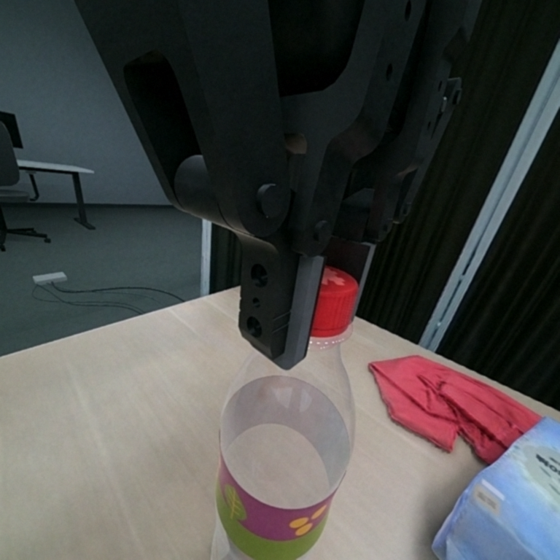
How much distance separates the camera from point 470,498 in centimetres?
19.5

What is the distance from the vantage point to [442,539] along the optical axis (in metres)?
0.20

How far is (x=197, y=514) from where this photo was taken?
222mm

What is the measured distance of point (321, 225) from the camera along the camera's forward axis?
5.0cm

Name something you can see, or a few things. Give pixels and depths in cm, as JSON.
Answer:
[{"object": "red cloth", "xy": [436, 403], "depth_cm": 36.4}]

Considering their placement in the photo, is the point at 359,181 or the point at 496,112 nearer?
the point at 359,181

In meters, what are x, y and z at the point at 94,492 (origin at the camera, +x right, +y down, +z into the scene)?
(-0.180, 0.206, 0.226)

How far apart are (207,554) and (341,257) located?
0.920 feet

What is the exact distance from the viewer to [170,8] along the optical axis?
2.2 cm

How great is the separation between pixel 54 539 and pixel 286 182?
33.9 cm

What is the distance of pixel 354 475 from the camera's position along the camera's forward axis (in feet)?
0.89

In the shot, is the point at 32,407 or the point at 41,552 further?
the point at 32,407

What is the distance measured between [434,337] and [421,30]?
0.94 m

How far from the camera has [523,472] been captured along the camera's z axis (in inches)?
8.74

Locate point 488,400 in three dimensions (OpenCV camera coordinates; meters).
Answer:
(0.326, 0.189, 0.366)

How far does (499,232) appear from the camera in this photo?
25.84 inches

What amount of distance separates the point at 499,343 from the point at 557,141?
55.0 centimetres

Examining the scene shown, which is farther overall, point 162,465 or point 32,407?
point 32,407
